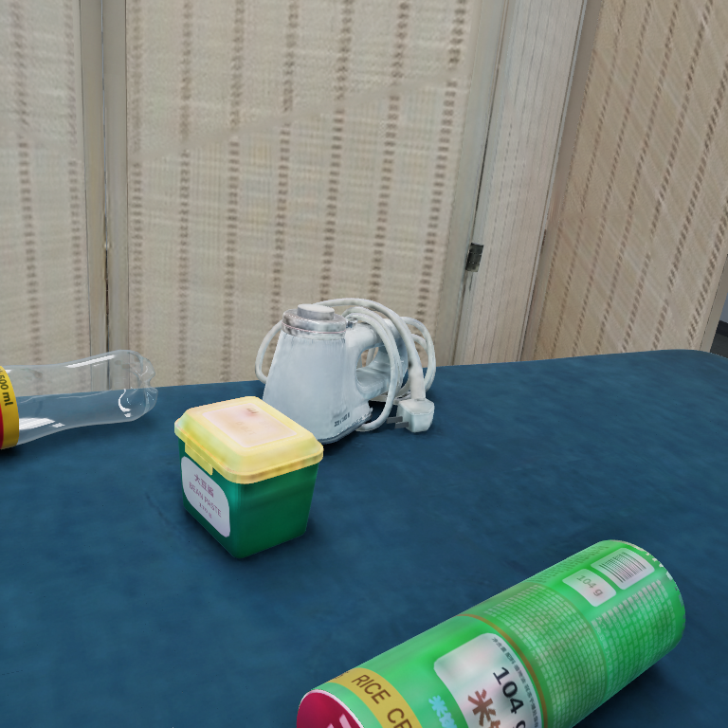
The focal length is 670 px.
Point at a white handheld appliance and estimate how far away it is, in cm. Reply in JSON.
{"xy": [305, 366], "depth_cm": 53.7}
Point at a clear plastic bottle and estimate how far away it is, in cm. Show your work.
Position in the image: (27, 418)
Endpoints: (70, 361), (80, 426)
Span in the image = √((80 − 70)² + (426 − 361)²) = 66 px
Actual span ≈ 5.2 cm
Depth = focal length × actual span ÷ span in the image = 670 × 5.2 ÷ 66 = 52.8 cm
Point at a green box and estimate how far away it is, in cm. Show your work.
Position in the image: (213, 503)
Endpoints: (182, 493), (308, 515)
Span in the image = √((308 − 182)² + (515 − 493)²) = 128 px
Actual span ≈ 8.8 cm
Depth = focal length × actual span ÷ span in the image = 670 × 8.8 ÷ 128 = 46.1 cm
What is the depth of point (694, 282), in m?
1.435
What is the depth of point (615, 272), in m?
1.377
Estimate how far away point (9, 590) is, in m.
0.374
